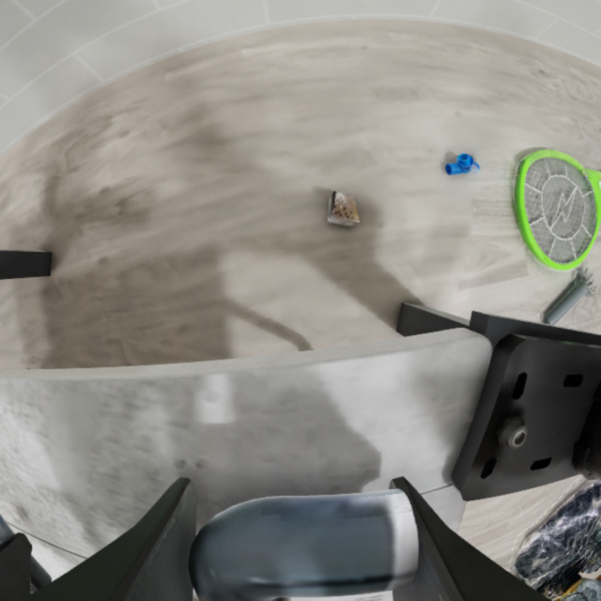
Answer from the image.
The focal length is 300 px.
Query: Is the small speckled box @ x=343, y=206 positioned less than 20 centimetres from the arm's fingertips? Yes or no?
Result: no
